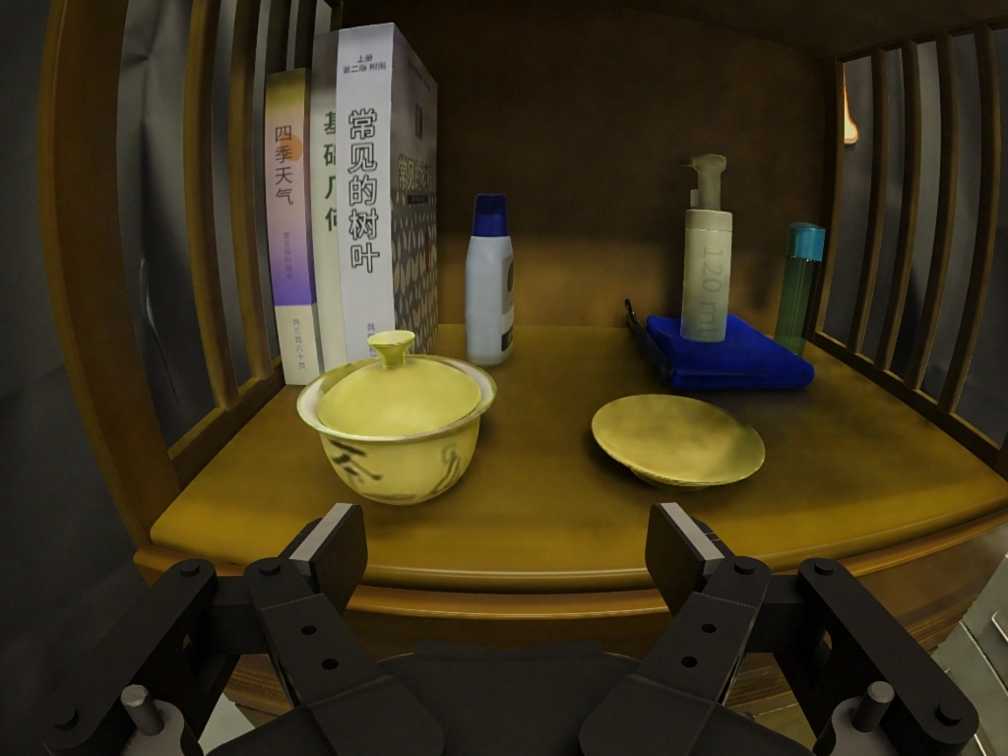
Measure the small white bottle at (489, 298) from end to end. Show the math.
Real size ≈ 10.3 cm
Opposite edges: (489, 237), (489, 367)
Size in the image = 367 − 237 = 130 px
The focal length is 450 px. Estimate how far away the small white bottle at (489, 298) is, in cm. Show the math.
Distance from the camera = focal length × real size ÷ size in the image = 450 × 10.3 ÷ 130 = 35.7 cm
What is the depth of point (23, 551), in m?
0.371
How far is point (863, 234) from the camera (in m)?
0.733
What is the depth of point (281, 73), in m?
0.236
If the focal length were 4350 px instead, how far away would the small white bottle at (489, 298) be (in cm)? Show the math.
Distance from the camera = focal length × real size ÷ size in the image = 4350 × 10.3 ÷ 130 = 344.7 cm
